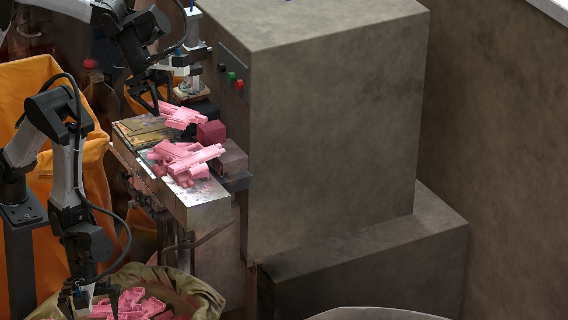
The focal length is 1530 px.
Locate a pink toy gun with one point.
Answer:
(178, 115)

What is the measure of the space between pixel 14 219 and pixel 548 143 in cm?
122.2

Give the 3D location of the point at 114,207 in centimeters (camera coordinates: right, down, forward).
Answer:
(-53.8, 15.1, 484.9)

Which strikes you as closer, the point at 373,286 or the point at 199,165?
the point at 199,165

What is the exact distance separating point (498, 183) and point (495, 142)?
105 millimetres

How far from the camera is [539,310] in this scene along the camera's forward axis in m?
3.71

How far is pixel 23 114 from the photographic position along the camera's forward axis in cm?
322.2

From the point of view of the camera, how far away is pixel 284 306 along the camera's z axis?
3.67 metres

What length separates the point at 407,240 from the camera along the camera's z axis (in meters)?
3.79

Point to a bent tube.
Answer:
(186,247)

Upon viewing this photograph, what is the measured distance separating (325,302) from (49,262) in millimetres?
811

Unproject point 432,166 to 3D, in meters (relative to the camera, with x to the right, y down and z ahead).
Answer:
(0.388, 0.016, 3.991)

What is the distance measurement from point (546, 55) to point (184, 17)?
0.82m

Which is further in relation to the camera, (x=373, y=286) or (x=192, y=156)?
(x=373, y=286)

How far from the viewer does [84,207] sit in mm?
3241

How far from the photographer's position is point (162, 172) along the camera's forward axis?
346.7cm

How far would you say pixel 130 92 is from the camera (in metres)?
3.42

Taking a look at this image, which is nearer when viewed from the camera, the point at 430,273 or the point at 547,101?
the point at 547,101

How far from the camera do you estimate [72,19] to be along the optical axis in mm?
4881
